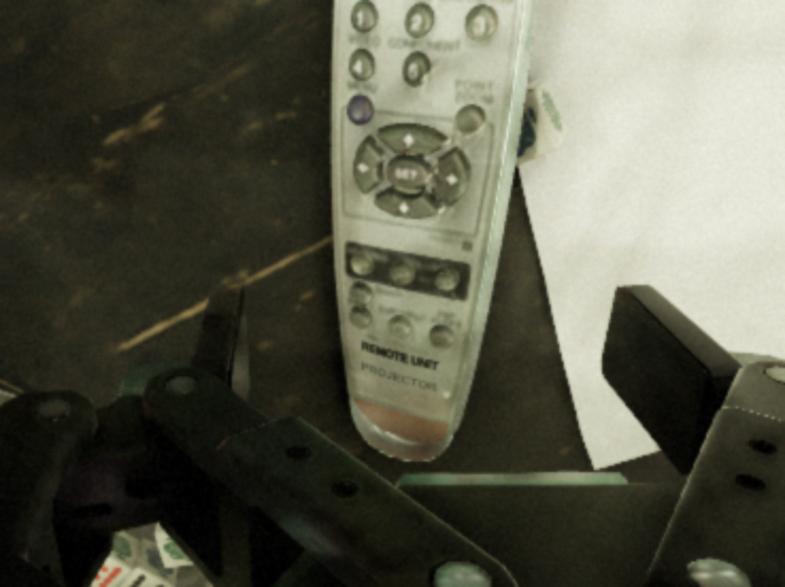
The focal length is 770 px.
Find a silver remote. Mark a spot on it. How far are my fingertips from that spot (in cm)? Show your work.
Where the fingertips would meet: at (421, 307), depth ≈ 17.2 cm
Silver remote: at (441, 217), depth ≈ 19.4 cm
Ahead = object depth − fingertip depth = 19.4 − 17.2 = 2.2 cm
Right of the fingertips ≈ 0.8 cm
Down from the fingertips ≈ -2.4 cm
Straight-line distance = √(ahead² + right² + down²) = √(2.2² + 0.8² + (-2.4)²) = 3.4 cm
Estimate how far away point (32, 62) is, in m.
0.200
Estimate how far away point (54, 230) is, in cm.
22.2
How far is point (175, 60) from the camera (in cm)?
20.0
